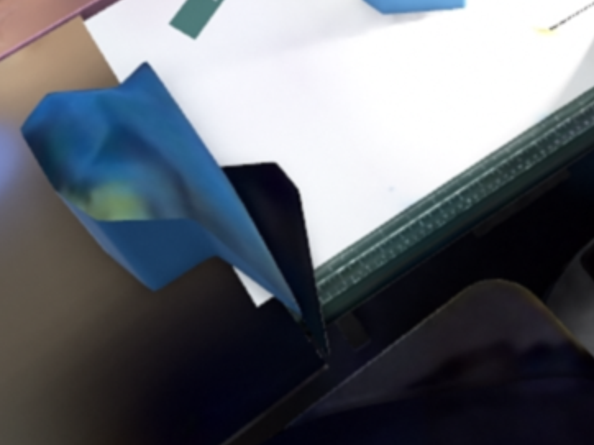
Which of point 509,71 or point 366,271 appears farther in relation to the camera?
point 509,71

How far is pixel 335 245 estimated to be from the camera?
592 millimetres

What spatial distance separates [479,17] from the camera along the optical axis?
67.7 centimetres

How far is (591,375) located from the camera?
0.61 m

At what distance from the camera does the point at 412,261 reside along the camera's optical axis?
23.44 inches

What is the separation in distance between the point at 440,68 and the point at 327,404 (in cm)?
41.7

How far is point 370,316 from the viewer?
1.27m

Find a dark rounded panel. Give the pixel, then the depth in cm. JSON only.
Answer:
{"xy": [481, 337], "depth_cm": 64.9}

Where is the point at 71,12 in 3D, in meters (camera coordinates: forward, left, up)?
(0.803, 0.320, 0.298)

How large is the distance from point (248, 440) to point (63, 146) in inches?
32.88

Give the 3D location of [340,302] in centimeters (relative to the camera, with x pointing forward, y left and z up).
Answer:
(57.9, -4.5, -8.4)

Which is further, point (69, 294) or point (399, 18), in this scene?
point (399, 18)

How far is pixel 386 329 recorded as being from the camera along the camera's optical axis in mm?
1251

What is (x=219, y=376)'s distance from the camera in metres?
0.56

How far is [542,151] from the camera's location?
1.957 ft

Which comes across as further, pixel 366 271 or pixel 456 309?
pixel 456 309

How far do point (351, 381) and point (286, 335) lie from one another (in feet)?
0.46

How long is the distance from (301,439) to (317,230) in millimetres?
230
